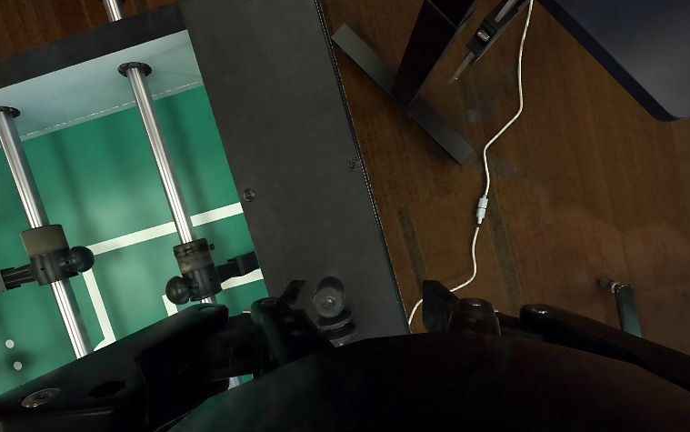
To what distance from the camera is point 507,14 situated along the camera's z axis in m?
0.327

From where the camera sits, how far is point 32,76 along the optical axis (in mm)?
285

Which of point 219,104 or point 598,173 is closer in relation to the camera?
point 219,104

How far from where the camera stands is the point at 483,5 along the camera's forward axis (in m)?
1.070

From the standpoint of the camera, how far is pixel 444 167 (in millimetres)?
1115

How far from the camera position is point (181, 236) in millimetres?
318

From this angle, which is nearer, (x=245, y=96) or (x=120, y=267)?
(x=245, y=96)

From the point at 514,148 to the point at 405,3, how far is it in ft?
2.062

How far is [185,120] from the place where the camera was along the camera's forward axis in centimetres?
39.2

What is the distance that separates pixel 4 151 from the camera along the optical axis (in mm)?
317

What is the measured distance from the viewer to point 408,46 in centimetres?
71.3

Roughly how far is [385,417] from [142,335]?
87mm

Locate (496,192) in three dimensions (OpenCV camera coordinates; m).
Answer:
(0.542, -0.084, 1.117)

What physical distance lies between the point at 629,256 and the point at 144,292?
147.0cm

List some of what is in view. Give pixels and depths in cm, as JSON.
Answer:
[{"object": "foosball rod", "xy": [195, 264], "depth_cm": 31.3}, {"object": "white cable", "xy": [479, 214], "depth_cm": 110.4}]

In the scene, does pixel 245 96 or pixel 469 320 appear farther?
pixel 245 96

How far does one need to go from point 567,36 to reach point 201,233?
4.336 ft

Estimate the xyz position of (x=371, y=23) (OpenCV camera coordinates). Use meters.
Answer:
(0.091, -0.668, 1.084)
